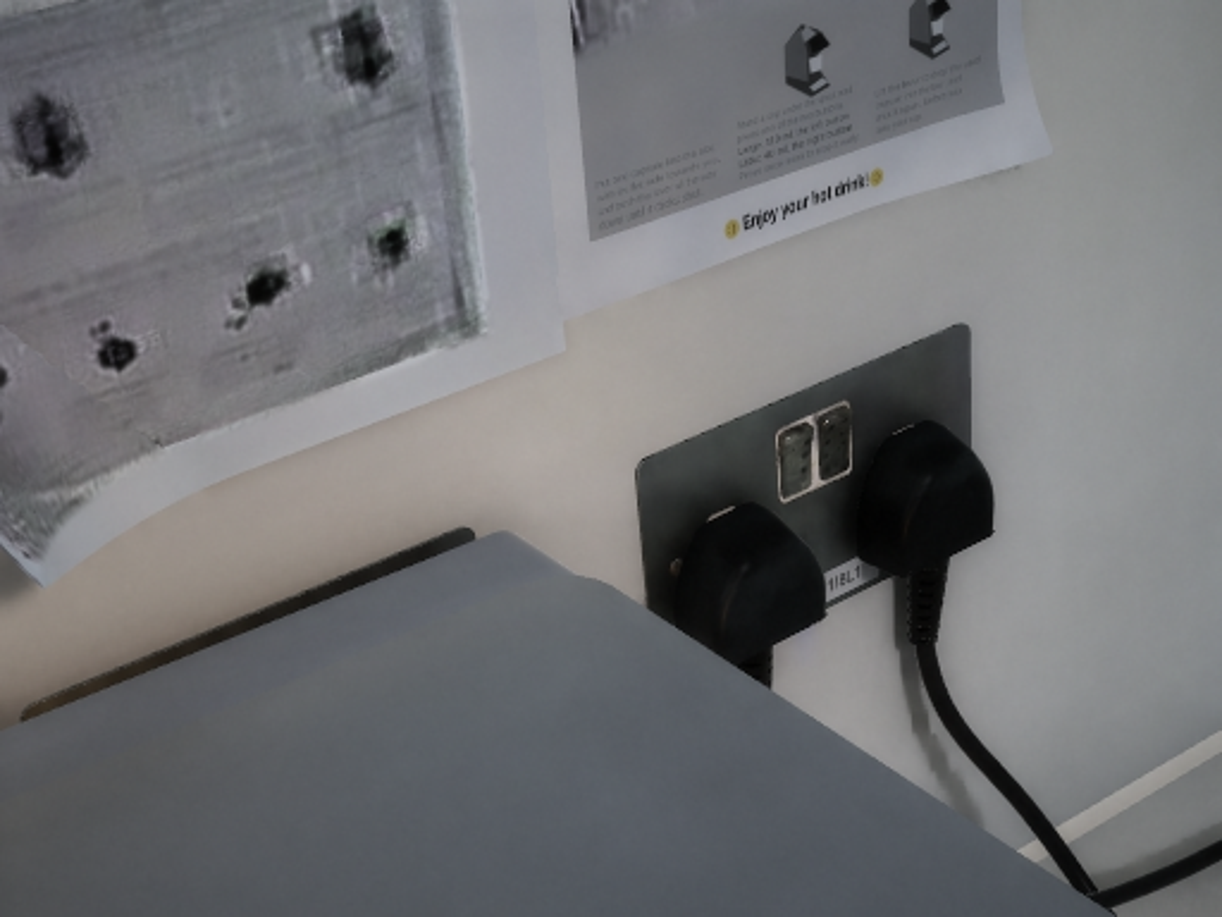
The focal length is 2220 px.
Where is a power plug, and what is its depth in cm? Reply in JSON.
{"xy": [929, 495], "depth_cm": 74.7}
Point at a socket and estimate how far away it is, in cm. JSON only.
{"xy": [736, 457], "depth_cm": 71.9}
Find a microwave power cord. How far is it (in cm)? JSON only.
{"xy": [1051, 837], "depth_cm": 82.3}
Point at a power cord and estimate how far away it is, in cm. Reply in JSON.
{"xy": [1163, 877], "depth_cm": 83.8}
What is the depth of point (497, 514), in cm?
66.8
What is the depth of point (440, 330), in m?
0.63
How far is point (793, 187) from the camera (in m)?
0.70
